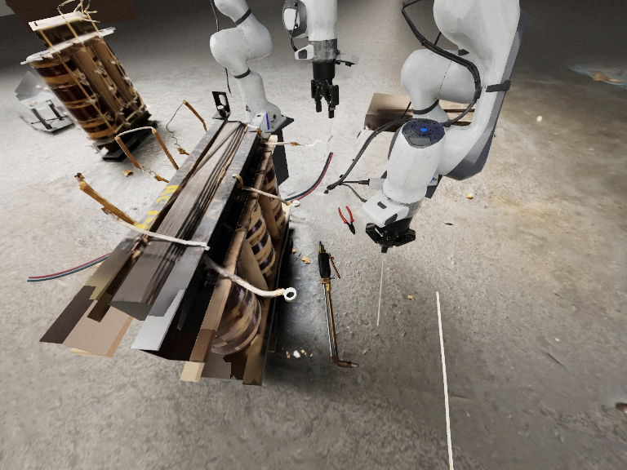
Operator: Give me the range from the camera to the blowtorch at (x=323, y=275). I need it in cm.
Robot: 100.1 cm
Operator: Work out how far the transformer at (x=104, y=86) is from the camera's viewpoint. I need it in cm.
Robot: 159.2 cm
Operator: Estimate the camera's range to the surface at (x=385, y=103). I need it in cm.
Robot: 194.8 cm
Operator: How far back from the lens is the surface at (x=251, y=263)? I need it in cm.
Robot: 72.1 cm
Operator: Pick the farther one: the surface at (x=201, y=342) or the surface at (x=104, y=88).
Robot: The surface at (x=104, y=88)
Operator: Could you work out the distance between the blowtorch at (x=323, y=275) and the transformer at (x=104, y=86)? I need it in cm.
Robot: 203.0 cm
